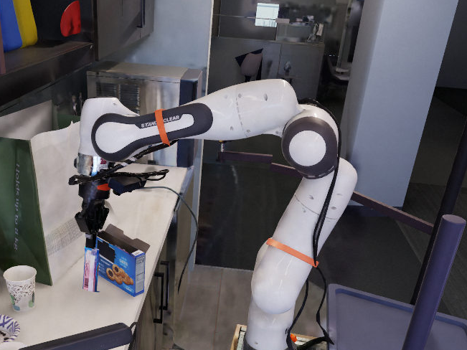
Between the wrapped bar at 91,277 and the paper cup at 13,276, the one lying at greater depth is the paper cup.
